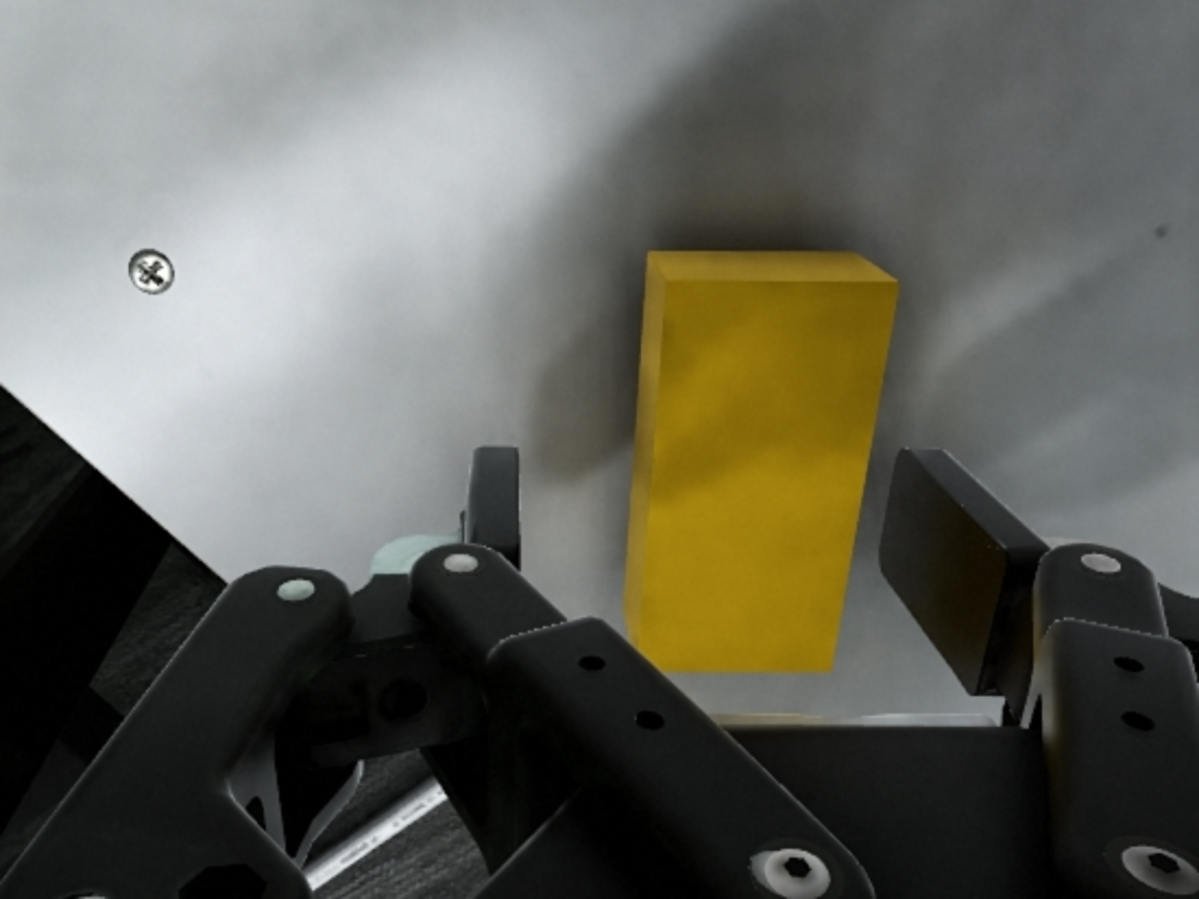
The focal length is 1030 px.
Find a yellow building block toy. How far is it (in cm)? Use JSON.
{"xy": [809, 337], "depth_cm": 14.4}
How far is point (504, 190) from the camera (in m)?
0.158
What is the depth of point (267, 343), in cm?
16.9
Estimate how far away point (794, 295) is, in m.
0.141
